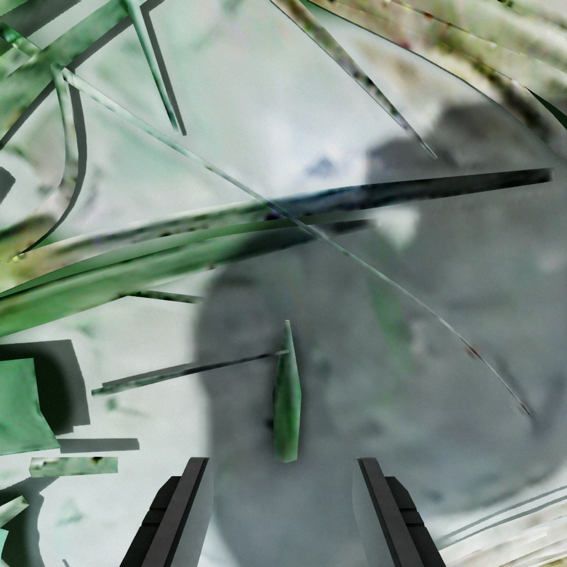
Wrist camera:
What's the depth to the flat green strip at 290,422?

13.5 centimeters

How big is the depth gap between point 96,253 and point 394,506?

5.3 centimeters

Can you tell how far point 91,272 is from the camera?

12.2 centimeters

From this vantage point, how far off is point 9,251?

12.4 centimeters

